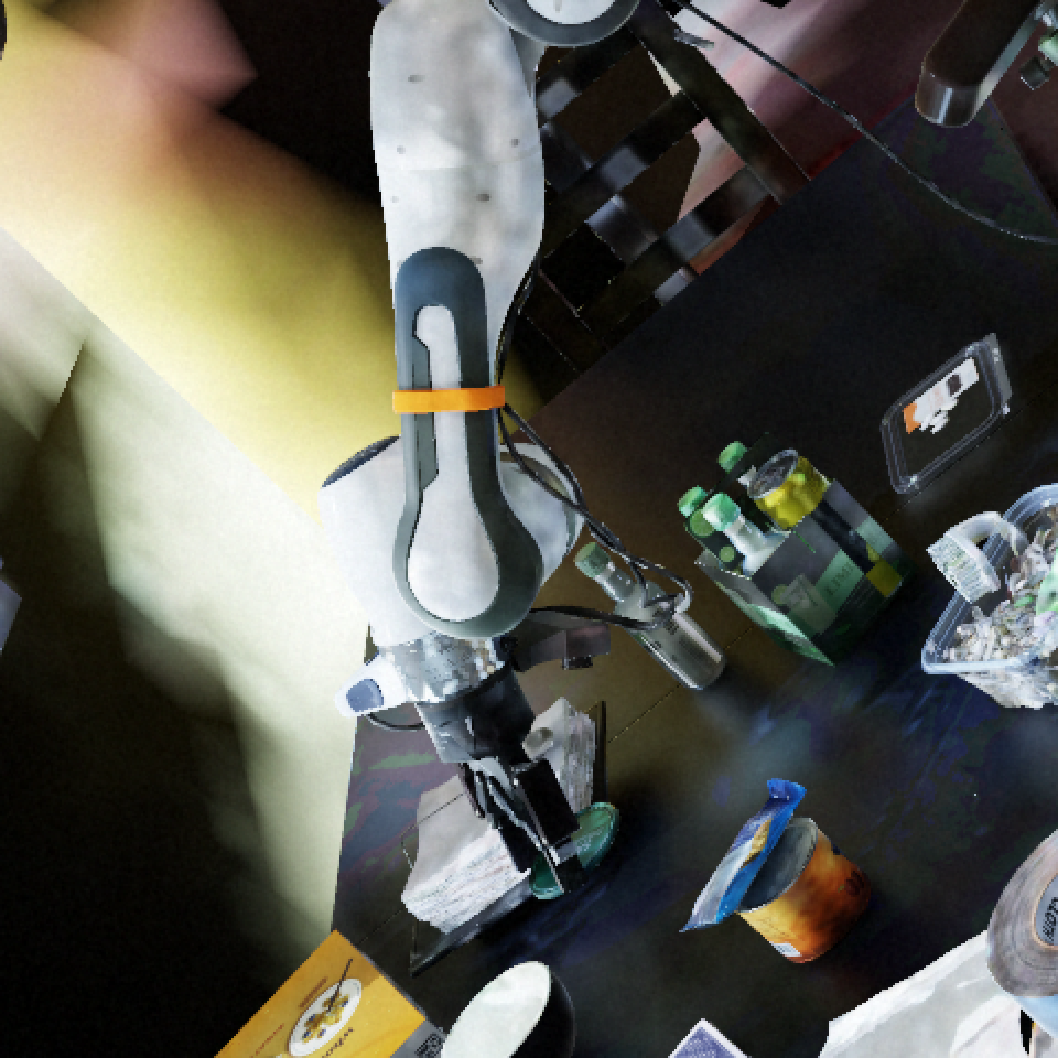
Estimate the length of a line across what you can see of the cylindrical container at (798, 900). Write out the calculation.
True size ≈ 8.2 cm
Endpoints: (765, 938), (841, 852)
Apparent size = √((841 − 765)² + (938 − 852)²) = 115 px
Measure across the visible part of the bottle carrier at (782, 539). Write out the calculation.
True size ≈ 17.2 cm
Endpoints: (718, 482), (872, 621)
Apparent size = √((872 − 718)² + (621 − 482)²) = 207 px
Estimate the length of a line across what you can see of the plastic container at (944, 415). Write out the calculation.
True size ≈ 13.7 cm
Endpoints: (886, 461), (1004, 369)
Apparent size = √((1004 − 886)² + (461 − 369)²) = 150 px
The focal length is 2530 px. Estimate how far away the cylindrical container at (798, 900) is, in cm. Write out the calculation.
Depth = focal length × true size ÷ apparent size = 2530 × 8.2 ÷ 115 = 180.4 cm
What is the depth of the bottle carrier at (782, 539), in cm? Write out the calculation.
Depth = focal length × true size ÷ apparent size = 2530 × 17.2 ÷ 207 = 210.2 cm
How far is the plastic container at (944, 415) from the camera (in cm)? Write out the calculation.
Depth = focal length × true size ÷ apparent size = 2530 × 13.7 ÷ 150 = 231.1 cm
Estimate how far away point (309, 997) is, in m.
2.22
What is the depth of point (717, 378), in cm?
277.7
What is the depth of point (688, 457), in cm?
266.7
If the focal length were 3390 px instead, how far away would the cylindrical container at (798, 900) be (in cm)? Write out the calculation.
Depth = focal length × true size ÷ apparent size = 3390 × 8.2 ÷ 115 = 241.7 cm
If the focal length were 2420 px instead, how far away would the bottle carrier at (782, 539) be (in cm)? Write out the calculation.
Depth = focal length × true size ÷ apparent size = 2420 × 17.2 ÷ 207 = 201.1 cm
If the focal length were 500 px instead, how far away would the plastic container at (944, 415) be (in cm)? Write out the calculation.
Depth = focal length × true size ÷ apparent size = 500 × 13.7 ÷ 150 = 45.7 cm
